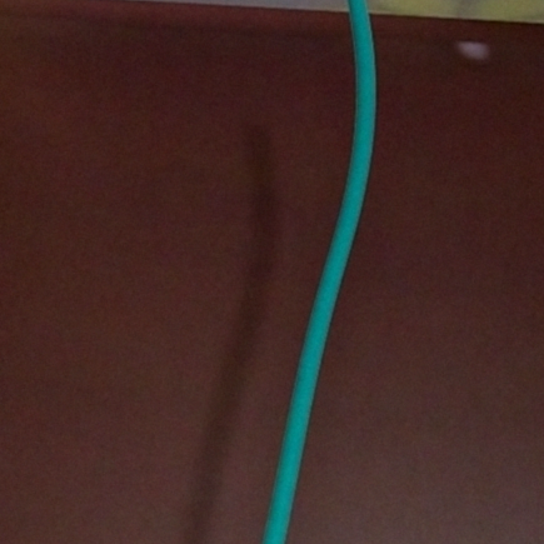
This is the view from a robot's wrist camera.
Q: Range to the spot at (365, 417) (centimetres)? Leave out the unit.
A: 17
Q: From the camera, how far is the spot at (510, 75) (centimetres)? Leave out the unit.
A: 20
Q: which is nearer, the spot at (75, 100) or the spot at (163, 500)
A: spot at (163, 500)
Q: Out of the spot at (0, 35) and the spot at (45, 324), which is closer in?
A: spot at (45, 324)
